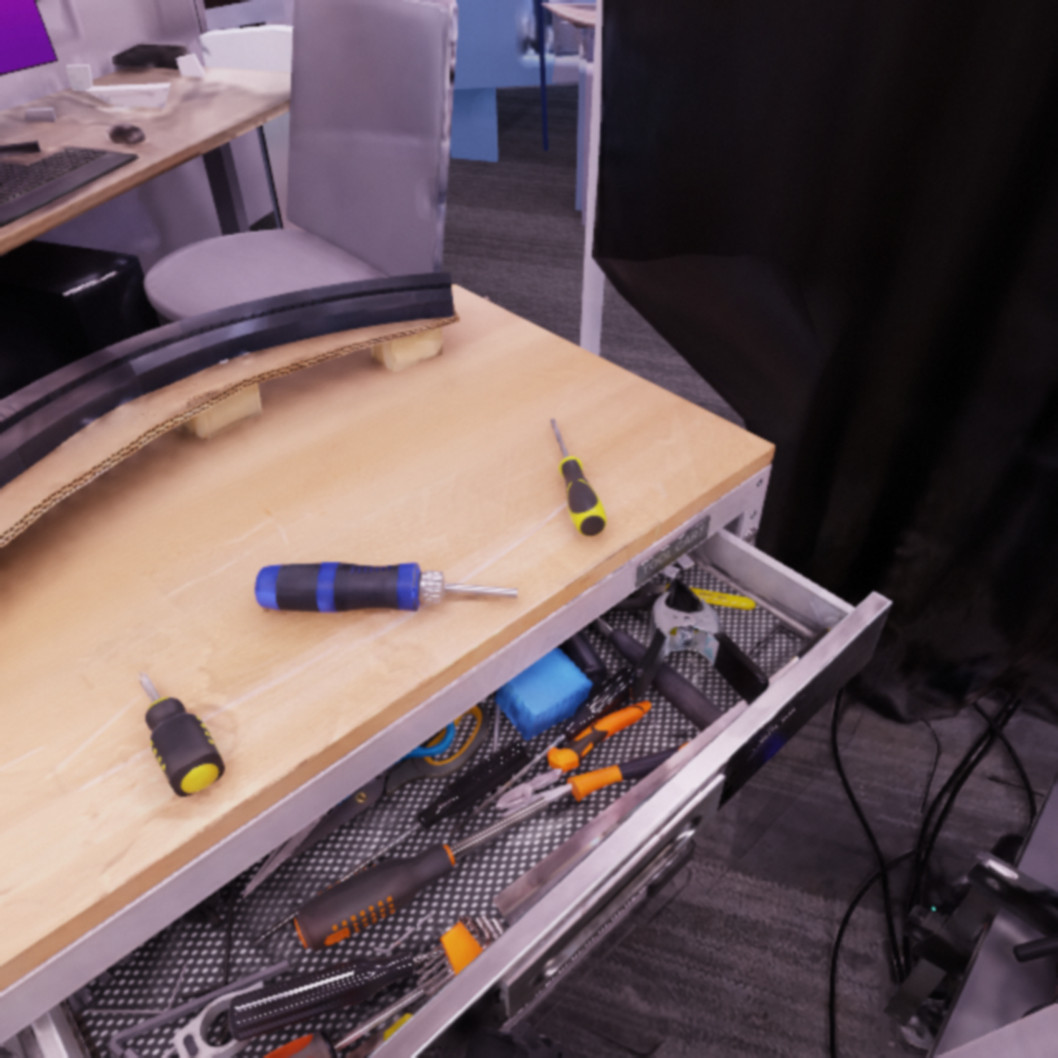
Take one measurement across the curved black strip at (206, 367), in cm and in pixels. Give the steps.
True size ≈ 11.2 cm
Edges: (186, 319), (233, 428)
Apparent size = √((233 − 186)² + (428 − 319)²) = 119 px
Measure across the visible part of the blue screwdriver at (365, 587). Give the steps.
True size ≈ 17.2 cm
Edges: (254, 587), (505, 587)
Apparent size = 505 − 254 = 251 px
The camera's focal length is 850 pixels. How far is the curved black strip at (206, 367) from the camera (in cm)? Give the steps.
Distance = focal length × true size ÷ apparent size = 850 × 11.2 ÷ 119 = 80.0 cm
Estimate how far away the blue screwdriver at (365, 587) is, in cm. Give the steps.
Distance = focal length × true size ÷ apparent size = 850 × 17.2 ÷ 251 = 58.2 cm
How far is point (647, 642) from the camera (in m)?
0.734
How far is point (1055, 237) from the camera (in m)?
1.087
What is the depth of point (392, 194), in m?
1.831
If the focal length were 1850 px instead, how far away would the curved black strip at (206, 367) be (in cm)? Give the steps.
Distance = focal length × true size ÷ apparent size = 1850 × 11.2 ÷ 119 = 174.1 cm
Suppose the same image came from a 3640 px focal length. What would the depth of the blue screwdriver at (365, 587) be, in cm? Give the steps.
Distance = focal length × true size ÷ apparent size = 3640 × 17.2 ÷ 251 = 249.4 cm
